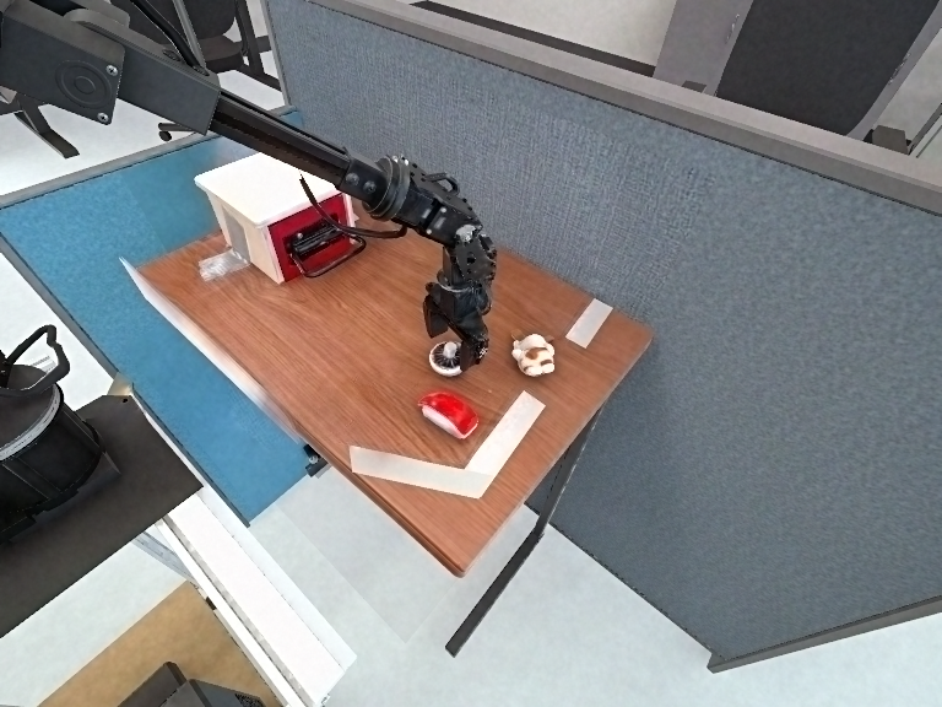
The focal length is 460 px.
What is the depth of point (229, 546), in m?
0.376
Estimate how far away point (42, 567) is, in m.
0.356
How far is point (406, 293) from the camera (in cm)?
62.6
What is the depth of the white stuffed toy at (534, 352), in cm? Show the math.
True size ≈ 4.9 cm
Endpoints: (511, 352), (554, 352)
Size in the image = 554 - 511 = 43 px
Depth = focal length · true size / size in the image = 460 · 4.9 / 43 = 52.4 cm
